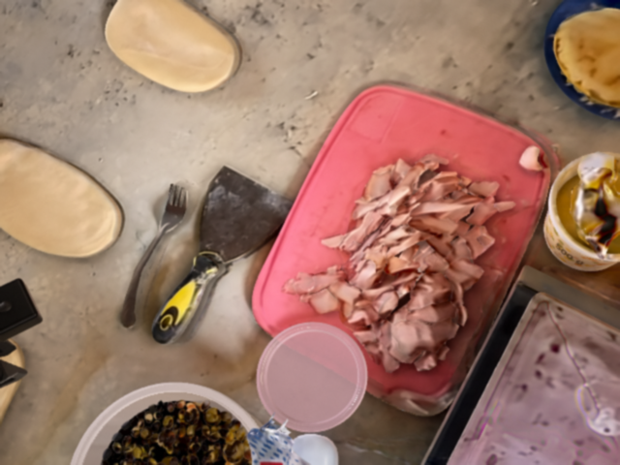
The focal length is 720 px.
**Question:** Quick sanity check: the ham strip at (487, 205) more than 100 cm out from the camera? Reply YES or NO.
**Answer:** NO

**Question:** For this image, determine the depth of the scraper at (241, 219). I need it in centimeters. No need to be exact.
**Answer:** 84 cm

**Question:** How far from the camera would you say the round translucent lid at (301, 377) is, in centimeters? No need to be exact.
**Answer:** 78 cm

**Question:** in the picture how much farther away the point at (483, 316) is than the point at (511, 440)
I need it in centimeters. No need to be exact.
**Answer:** 14 cm

**Question:** How far into the scene is the point at (45, 210), counting from the camera, in centimeters? No need to be exact.
**Answer:** 87 cm

**Question:** What is the depth separation between the point at (481, 231) and the point at (222, 47), the farther of the two, in centimeters? No need to be exact.
**Answer:** 12 cm

